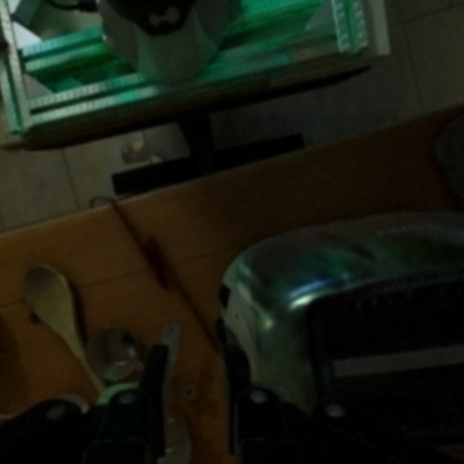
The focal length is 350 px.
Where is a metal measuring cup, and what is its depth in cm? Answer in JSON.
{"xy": [97, 350], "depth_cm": 40.5}
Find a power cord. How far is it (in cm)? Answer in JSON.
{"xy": [153, 246], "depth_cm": 39.3}
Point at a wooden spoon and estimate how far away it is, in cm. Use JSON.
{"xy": [48, 304], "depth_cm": 41.0}
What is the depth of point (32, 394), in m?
0.429
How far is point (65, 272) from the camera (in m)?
0.411
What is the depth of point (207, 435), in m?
0.411
